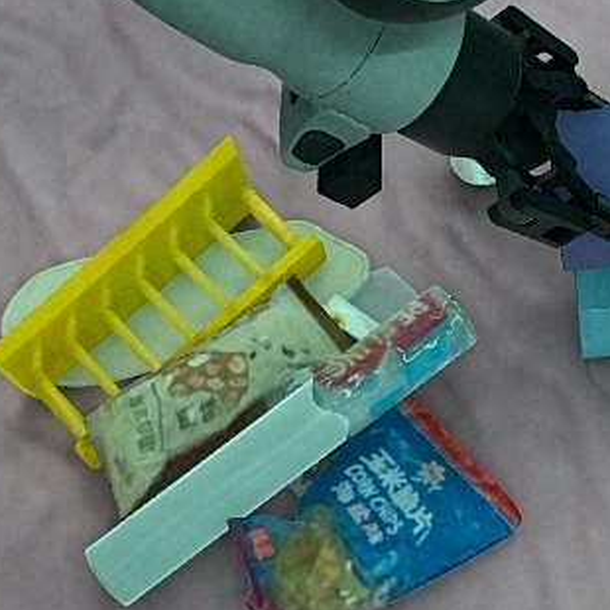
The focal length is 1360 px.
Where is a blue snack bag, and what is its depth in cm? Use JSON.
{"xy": [382, 512], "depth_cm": 87.4}
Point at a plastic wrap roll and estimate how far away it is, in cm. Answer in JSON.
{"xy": [406, 333], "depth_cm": 88.6}
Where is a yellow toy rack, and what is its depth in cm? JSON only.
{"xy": [67, 313], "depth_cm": 91.8}
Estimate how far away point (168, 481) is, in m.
0.910
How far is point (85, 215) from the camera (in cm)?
104.5
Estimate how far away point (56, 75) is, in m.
1.109
